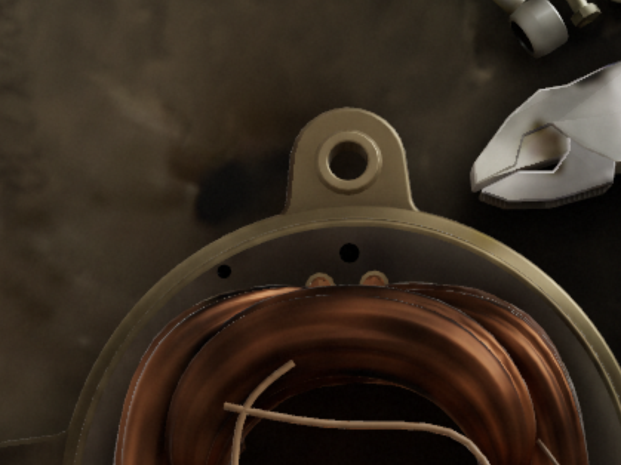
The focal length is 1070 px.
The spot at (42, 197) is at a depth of 0.235m.
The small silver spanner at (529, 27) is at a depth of 0.224m.
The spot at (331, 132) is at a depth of 0.200m.
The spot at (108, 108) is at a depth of 0.239m.
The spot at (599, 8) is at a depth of 0.238m.
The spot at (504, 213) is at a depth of 0.229m.
